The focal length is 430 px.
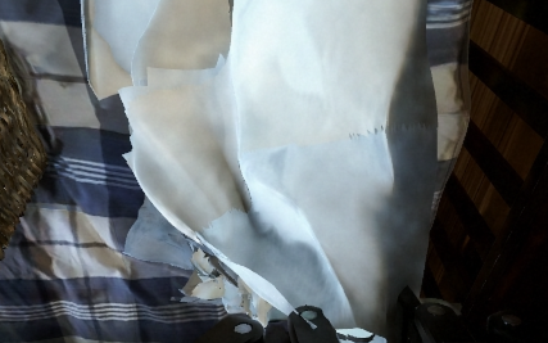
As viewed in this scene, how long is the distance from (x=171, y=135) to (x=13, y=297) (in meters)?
0.75

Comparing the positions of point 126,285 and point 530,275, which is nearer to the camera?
point 530,275

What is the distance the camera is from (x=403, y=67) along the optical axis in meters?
0.11

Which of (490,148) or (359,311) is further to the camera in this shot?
(490,148)

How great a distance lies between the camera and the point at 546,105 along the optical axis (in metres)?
0.52

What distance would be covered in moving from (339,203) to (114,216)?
0.65m

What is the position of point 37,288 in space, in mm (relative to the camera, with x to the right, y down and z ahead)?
(-423, 209, 784)

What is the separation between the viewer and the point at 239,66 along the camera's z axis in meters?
0.17

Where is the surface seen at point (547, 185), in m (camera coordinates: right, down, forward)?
(0.303, 0.015, 0.468)

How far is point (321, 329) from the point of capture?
0.11 meters

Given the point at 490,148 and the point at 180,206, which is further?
the point at 490,148

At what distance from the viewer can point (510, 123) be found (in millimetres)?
1459

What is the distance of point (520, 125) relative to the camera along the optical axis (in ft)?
4.80

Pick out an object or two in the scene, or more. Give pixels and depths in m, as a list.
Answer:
- white cloth (288,104): 0.150 m

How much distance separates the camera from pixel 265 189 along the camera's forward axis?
0.463 feet

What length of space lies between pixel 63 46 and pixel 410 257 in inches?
22.22

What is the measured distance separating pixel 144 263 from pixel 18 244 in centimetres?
20.7

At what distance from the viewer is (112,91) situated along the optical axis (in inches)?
17.47
